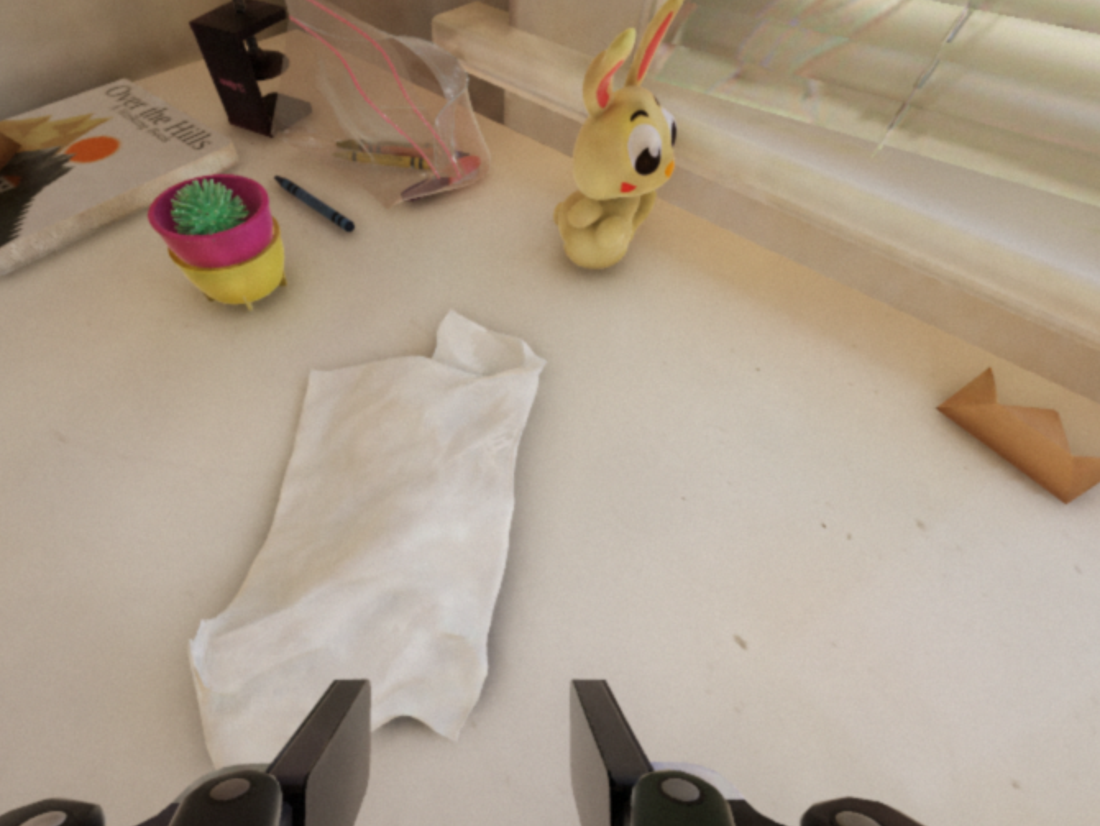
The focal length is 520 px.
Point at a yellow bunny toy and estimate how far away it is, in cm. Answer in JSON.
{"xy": [627, 171], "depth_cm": 26.2}
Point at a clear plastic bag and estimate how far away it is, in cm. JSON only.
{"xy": [330, 102], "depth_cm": 35.6}
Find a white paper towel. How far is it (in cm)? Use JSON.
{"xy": [363, 467], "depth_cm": 22.7}
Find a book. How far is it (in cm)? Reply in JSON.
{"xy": [122, 137], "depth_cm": 38.1}
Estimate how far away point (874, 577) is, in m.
0.217
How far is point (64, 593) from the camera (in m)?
0.209
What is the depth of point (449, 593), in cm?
18.8
